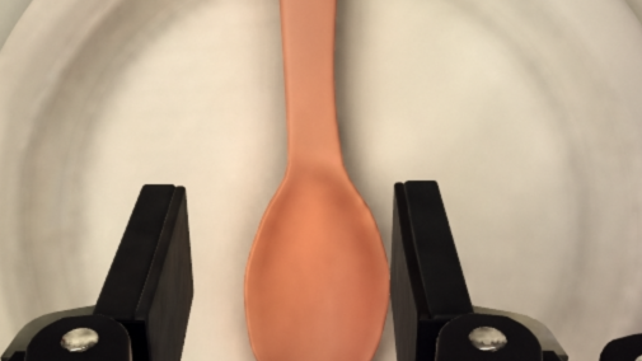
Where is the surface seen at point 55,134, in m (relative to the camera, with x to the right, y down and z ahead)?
(-0.065, -0.011, 0.210)

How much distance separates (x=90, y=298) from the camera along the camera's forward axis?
0.712 ft

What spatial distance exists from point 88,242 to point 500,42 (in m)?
0.118

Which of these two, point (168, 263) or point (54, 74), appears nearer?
point (168, 263)

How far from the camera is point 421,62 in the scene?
0.222 m

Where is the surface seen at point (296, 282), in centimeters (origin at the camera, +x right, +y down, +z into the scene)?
(-0.6, 2.6, 21.5)

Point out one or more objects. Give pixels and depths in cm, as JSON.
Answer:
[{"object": "pink utensil", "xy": [321, 298], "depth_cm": 21.5}]

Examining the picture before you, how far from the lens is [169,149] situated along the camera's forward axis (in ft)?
0.721

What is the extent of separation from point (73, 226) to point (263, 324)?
0.179 feet

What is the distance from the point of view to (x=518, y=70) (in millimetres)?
222

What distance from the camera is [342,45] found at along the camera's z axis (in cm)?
22.2

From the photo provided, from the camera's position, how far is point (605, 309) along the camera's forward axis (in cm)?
20.8

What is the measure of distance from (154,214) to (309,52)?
0.087 m

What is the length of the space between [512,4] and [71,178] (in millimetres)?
119

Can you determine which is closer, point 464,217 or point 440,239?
point 440,239

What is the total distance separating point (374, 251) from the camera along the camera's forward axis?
210mm

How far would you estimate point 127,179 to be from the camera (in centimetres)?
21.9
